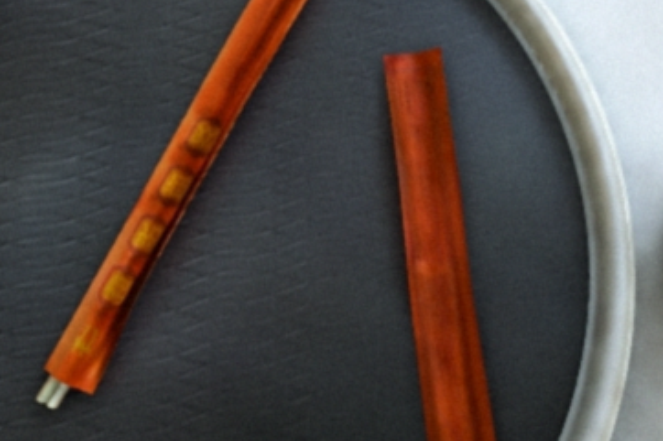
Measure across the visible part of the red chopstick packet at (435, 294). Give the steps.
Real span ≈ 2.8 cm
Edges: (410, 297), (472, 290)
Span in pixels = sqrt((472 - 410)^2 + (297 - 290)^2) = 62 px
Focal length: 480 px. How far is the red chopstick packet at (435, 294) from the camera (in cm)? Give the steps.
Depth = focal length * real span / span in pixels = 480 * 2.8 / 62 = 21.7 cm
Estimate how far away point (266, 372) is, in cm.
21.9
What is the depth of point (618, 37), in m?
0.268
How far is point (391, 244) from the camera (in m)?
0.228
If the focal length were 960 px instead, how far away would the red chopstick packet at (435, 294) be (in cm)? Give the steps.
Depth = focal length * real span / span in pixels = 960 * 2.8 / 62 = 43.4 cm
